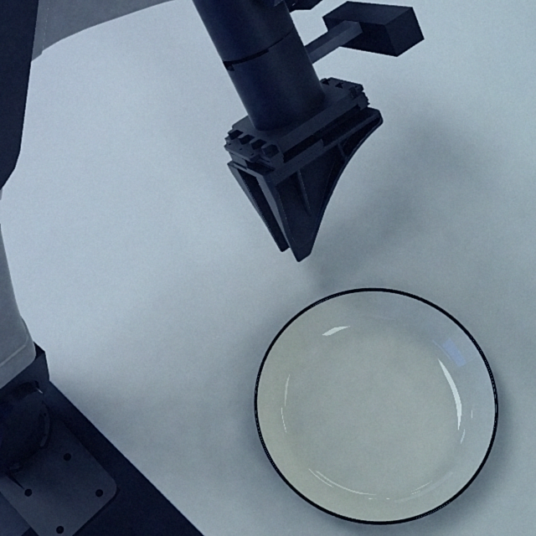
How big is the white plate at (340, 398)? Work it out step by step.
Physical size: about 18.2 cm
Opposite edges: (253, 406), (498, 406)
Size in the image = 498 - 253 = 245 px
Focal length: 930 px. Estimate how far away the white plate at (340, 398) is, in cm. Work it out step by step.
Distance from the camera = focal length * physical size / size in the image = 930 * 18.2 / 245 = 69.1 cm
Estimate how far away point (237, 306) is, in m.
0.77
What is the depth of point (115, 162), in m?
0.83
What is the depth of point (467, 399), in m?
0.71
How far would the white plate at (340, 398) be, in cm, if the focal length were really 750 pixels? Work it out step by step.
Distance from the camera = focal length * physical size / size in the image = 750 * 18.2 / 245 = 55.7 cm
